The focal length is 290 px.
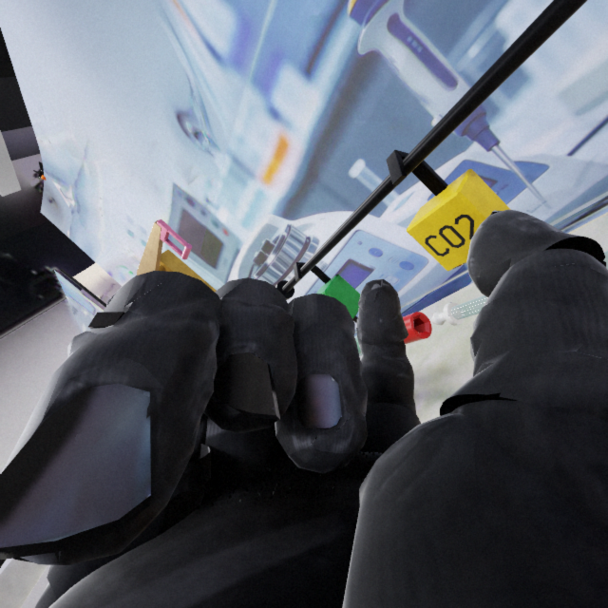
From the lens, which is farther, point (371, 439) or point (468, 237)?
point (468, 237)

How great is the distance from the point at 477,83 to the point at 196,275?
335 millimetres

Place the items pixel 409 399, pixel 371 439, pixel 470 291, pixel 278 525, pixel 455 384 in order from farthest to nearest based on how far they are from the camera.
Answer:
pixel 470 291, pixel 455 384, pixel 409 399, pixel 371 439, pixel 278 525

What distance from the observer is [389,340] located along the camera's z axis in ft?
0.401

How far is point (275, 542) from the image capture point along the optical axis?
4.4cm

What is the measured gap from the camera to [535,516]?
0.080ft

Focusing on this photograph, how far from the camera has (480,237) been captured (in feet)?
0.250

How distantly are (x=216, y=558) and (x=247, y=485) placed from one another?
0.026 meters

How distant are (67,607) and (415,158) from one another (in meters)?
0.143

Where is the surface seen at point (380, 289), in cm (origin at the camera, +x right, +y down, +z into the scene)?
(3.2, -0.6, 12.3)

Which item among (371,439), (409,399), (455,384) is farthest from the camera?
(455,384)

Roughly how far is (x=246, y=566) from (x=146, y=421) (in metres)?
0.026

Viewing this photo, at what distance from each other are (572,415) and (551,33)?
9.9cm

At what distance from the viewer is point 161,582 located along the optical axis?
0.121 feet

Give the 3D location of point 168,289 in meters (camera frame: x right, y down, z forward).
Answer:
(-0.024, -0.003, 0.052)

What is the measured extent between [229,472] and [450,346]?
383 mm

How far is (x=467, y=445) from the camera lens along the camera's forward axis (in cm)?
3.3

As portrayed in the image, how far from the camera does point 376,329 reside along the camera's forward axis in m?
0.121

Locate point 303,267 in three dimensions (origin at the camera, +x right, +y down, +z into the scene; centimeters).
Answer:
(0.0, -2.6, 20.6)

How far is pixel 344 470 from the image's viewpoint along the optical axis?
2.85 inches

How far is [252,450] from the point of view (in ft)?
0.230

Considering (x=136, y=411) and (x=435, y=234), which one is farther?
(x=435, y=234)

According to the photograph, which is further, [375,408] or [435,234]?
[435,234]
